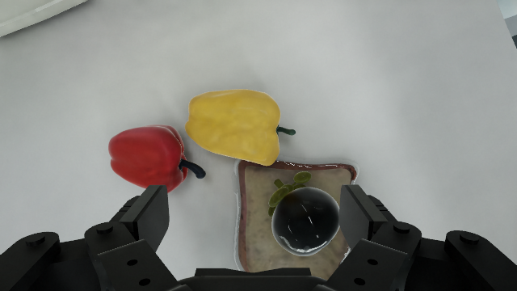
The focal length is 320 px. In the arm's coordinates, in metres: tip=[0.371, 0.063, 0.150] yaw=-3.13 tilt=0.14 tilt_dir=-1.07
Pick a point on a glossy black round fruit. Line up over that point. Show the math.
Glossy black round fruit: pixel (306, 229)
Where the gripper would land: (264, 155)
Gap right in the picture: about 0.035 m
Gap up in the picture: about -0.059 m
Picture right, in the arm's axes = (cos(yaw), sin(yaw)) = (cos(-3.13), sin(-3.13)) = (-1.000, -0.012)
Picture up, in the arm's axes = (-sin(yaw), cos(yaw)) = (0.012, -1.000)
Move = gap right * picture right + gap up * picture up = 0.035 * (-1.000, -0.012) + (-0.059) * (0.012, -1.000) = (-0.036, 0.059) m
Target = tip + move = (0.371, 0.063) + (-0.036, 0.059) = (0.335, 0.122) m
Length of the move = sqrt((-0.036)^2 + 0.059^2) = 0.069 m
Lined up before moving (within 0.02 m)? 0.069 >= 0.02, so no
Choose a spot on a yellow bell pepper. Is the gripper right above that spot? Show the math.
Yellow bell pepper: pixel (209, 120)
Where the gripper would land: (264, 155)
Gap right in the picture: about -0.048 m
Gap up in the picture: about 0.029 m
Picture right, in the arm's axes = (cos(yaw), sin(yaw)) = (cos(-3.13), sin(-3.13)) = (-1.000, -0.012)
Picture up, in the arm's axes = (-sin(yaw), cos(yaw)) = (0.012, -1.000)
Move = gap right * picture right + gap up * picture up = -0.048 * (-1.000, -0.012) + 0.029 * (0.012, -1.000) = (0.048, -0.028) m
Target = tip + move = (0.371, 0.063) + (0.048, -0.028) = (0.419, 0.035) m
Length of the move = sqrt(0.048^2 + (-0.028)^2) = 0.056 m
Lined up (within 0.02 m)? 0.056 >= 0.02, so no
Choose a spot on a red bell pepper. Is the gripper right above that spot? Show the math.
Red bell pepper: pixel (140, 159)
Where the gripper would land: (264, 155)
Gap right in the picture: about -0.108 m
Gap up in the picture: about -0.005 m
Picture right, in the arm's axes = (cos(yaw), sin(yaw)) = (cos(-3.13), sin(-3.13)) = (-1.000, -0.012)
Picture up, in the arm's axes = (-sin(yaw), cos(yaw)) = (0.012, -1.000)
Move = gap right * picture right + gap up * picture up = -0.108 * (-1.000, -0.012) + (-0.005) * (0.012, -1.000) = (0.108, 0.006) m
Target = tip + move = (0.371, 0.063) + (0.108, 0.006) = (0.479, 0.069) m
Length of the move = sqrt(0.108^2 + 0.006^2) = 0.108 m
Lined up (within 0.02 m)? 0.108 >= 0.02, so no
